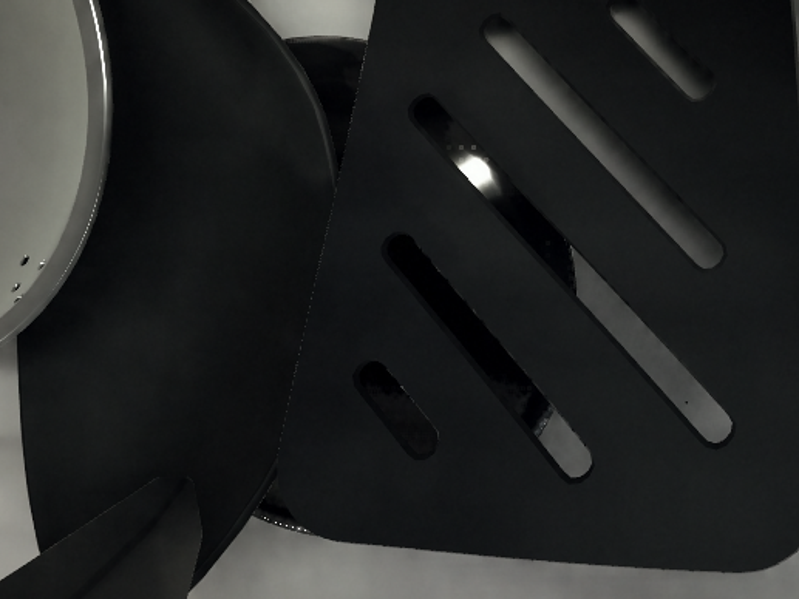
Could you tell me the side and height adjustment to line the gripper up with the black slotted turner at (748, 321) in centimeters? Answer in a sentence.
You point straight at the black slotted turner at (748, 321) after moving 3 centimetres right and 2 centimetres up.

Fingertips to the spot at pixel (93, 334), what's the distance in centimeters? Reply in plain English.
Straight-line range from the fingertips to the spot at pixel (93, 334): 10 centimetres.

